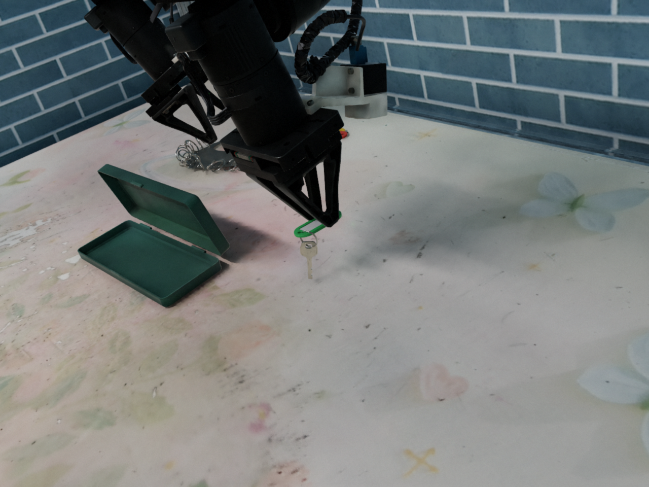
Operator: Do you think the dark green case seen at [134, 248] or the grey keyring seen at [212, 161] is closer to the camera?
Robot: The dark green case
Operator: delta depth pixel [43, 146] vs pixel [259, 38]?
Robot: About 0.74 metres
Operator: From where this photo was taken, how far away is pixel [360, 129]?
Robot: About 0.86 metres
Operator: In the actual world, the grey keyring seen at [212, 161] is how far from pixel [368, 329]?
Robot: About 0.44 metres
